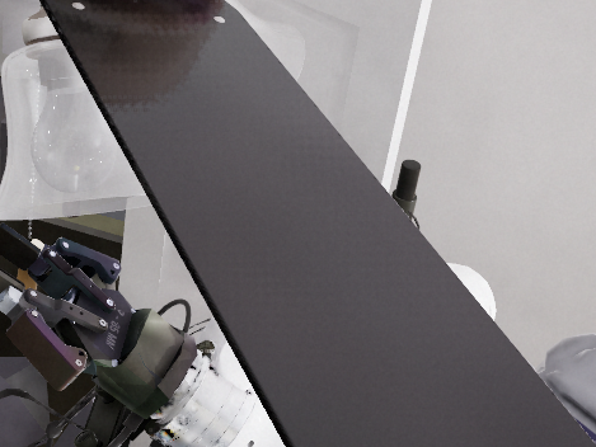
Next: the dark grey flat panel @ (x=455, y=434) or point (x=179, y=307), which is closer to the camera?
The dark grey flat panel @ (x=455, y=434).
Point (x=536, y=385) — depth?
0.61 meters.
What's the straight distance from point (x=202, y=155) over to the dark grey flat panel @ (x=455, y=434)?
0.20 meters.
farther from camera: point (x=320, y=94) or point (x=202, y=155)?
Point (x=320, y=94).
